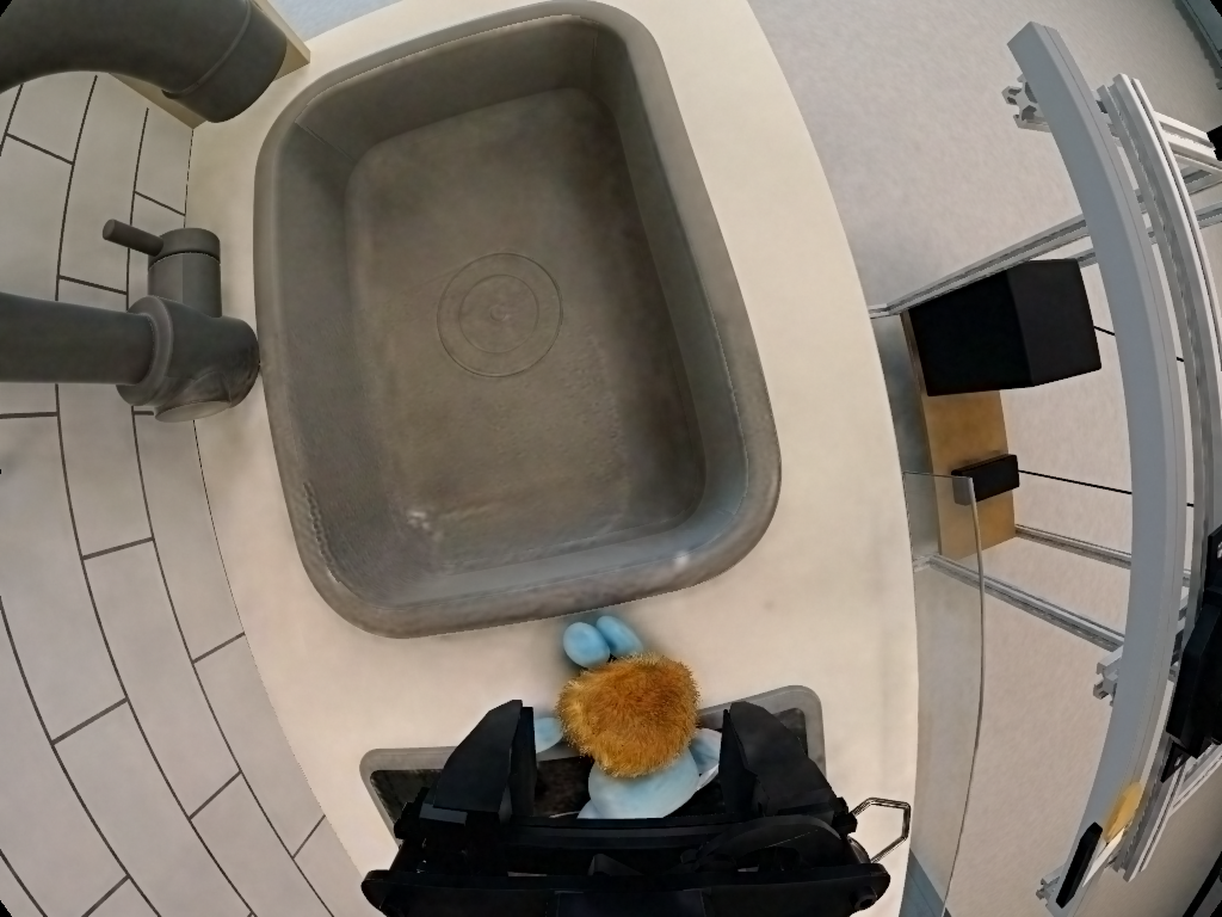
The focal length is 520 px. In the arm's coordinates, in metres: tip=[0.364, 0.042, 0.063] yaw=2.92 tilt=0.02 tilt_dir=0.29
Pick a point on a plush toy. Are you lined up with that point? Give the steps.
Plush toy: pixel (636, 770)
Going straight down, the gripper lands at: (624, 728)
Offset right in the image ≈ 0.005 m
Offset up in the image ≈ -0.016 m
Image right, in the arm's axes = (cos(yaw), sin(yaw)) = (cos(2.92), sin(2.92)) = (-0.976, 0.220)
Image up, in the arm's axes = (-sin(yaw), cos(yaw)) = (-0.220, -0.976)
Move = offset right * image right + offset up * image up = 0.005 * (-0.976, 0.220) + (-0.016) * (-0.220, -0.976) = (-0.001, 0.017) m
Goal = tip + move = (0.364, 0.042) + (-0.001, 0.017) = (0.363, 0.059) m
Distance to move = sqrt((-0.001)^2 + 0.017^2) = 0.017 m
Lined up (within 0.02 m)? 0.017 < 0.02, so yes
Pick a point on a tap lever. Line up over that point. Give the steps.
Tap lever: pixel (205, 241)
Going straight down, the gripper lands at: (624, 728)
Offset right in the image ≈ -0.155 m
Offset up in the image ≈ 0.161 m
Image right, in the arm's axes = (cos(yaw), sin(yaw)) = (cos(2.92), sin(2.92)) = (-0.976, 0.220)
Image up, in the arm's axes = (-sin(yaw), cos(yaw)) = (-0.220, -0.976)
Move = offset right * image right + offset up * image up = -0.155 * (-0.976, 0.220) + 0.161 * (-0.220, -0.976) = (0.116, -0.191) m
Goal = tip + move = (0.364, 0.042) + (0.116, -0.191) = (0.480, -0.149) m
Distance to move = sqrt(0.116^2 + (-0.191)^2) = 0.223 m
Lined up to begin with (within 0.02 m)? 0.223 >= 0.02, so no
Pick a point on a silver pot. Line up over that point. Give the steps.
Silver pot: pixel (865, 856)
Going straight down, the gripper lands at: (624, 728)
Offset right in the image ≈ 0.096 m
Offset up in the image ≈ -0.074 m
Image right, in the arm's axes = (cos(yaw), sin(yaw)) = (cos(2.92), sin(2.92)) = (-0.976, 0.220)
Image up, in the arm's axes = (-sin(yaw), cos(yaw)) = (-0.220, -0.976)
Move = offset right * image right + offset up * image up = 0.096 * (-0.976, 0.220) + (-0.074) * (-0.220, -0.976) = (-0.077, 0.093) m
Goal = tip + move = (0.364, 0.042) + (-0.077, 0.093) = (0.287, 0.135) m
Distance to move = sqrt((-0.077)^2 + 0.093^2) = 0.121 m
Lined up to begin with (within 0.02 m)? 0.121 >= 0.02, so no
